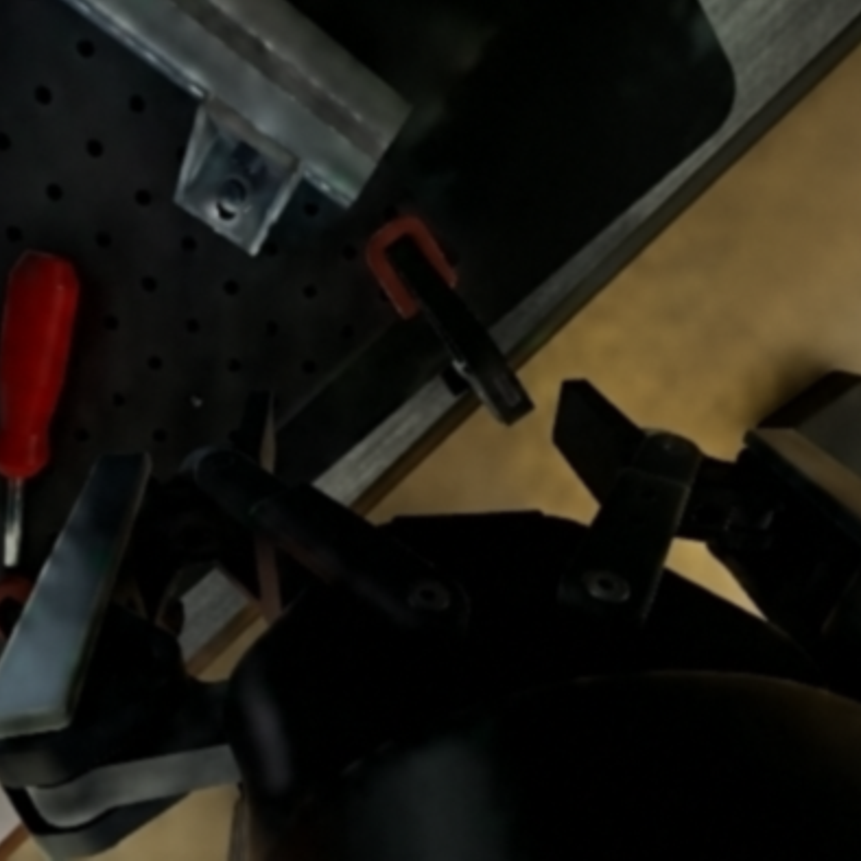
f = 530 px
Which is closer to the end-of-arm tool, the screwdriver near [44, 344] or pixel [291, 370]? Should be pixel [291, 370].
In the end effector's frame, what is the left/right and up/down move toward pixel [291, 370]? It's 1.7 inches to the left and 1.0 inches down.
